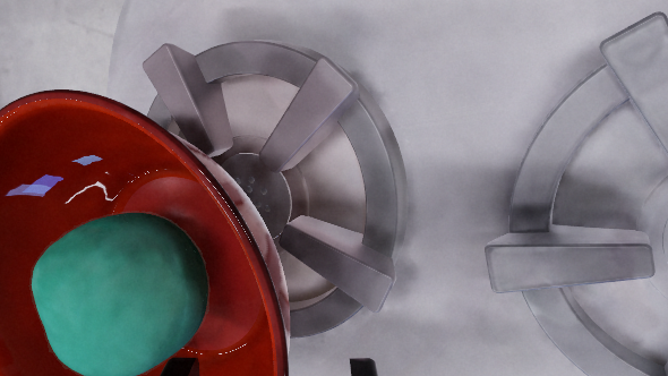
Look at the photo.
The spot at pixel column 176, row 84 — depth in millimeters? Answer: Approximately 215 millimetres
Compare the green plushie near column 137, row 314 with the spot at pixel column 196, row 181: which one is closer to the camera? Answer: The green plushie near column 137, row 314
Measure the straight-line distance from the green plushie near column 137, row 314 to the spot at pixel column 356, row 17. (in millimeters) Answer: Approximately 135 millimetres
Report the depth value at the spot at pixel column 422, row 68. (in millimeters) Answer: Approximately 199 millimetres
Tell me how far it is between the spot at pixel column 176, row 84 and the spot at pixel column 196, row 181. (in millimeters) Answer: Approximately 40 millimetres
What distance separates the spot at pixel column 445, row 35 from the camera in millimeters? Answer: Approximately 193 millimetres
